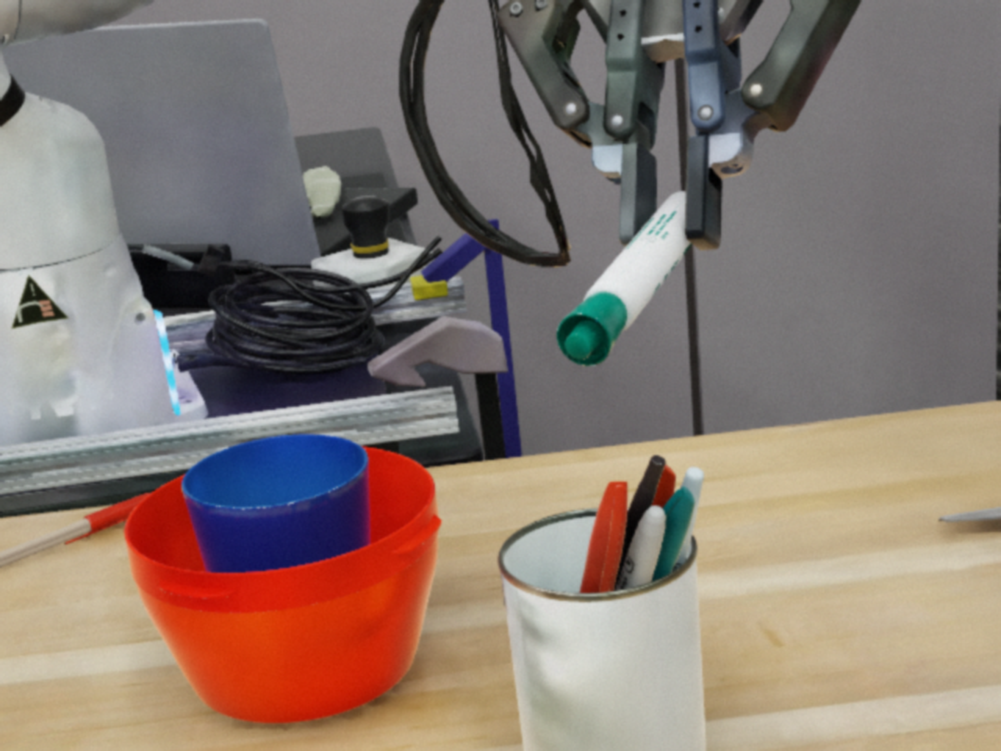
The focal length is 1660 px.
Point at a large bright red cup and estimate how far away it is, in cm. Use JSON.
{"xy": [269, 654], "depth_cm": 68.2}
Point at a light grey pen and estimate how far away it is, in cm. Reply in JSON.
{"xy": [637, 556], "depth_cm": 58.4}
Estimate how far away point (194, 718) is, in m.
0.725
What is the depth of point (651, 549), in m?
0.581
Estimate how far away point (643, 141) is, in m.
0.607
